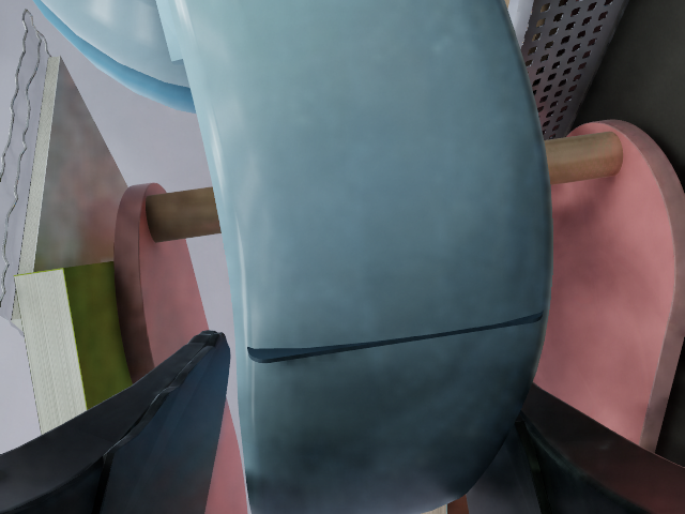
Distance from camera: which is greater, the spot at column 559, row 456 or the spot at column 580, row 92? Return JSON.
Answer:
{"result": "spot at column 580, row 92"}
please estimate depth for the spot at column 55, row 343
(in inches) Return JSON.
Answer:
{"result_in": 10.6}
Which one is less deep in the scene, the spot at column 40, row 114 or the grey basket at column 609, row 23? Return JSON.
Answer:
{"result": "spot at column 40, row 114"}
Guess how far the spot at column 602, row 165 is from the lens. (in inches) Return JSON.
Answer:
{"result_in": 15.8}
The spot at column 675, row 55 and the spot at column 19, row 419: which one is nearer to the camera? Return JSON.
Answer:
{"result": "spot at column 675, row 55"}
